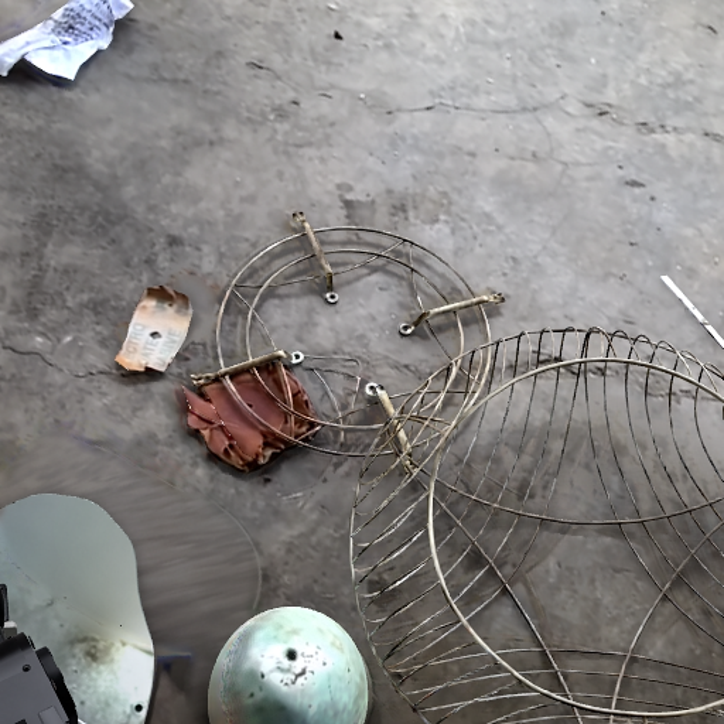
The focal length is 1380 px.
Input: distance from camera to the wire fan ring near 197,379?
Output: 1.14 meters.
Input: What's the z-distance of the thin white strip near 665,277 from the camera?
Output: 1.26 meters.
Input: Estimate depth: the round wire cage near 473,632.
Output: 0.93 meters.
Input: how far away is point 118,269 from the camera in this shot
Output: 1.21 meters.
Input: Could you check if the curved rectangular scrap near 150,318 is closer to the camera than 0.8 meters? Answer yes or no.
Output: No.
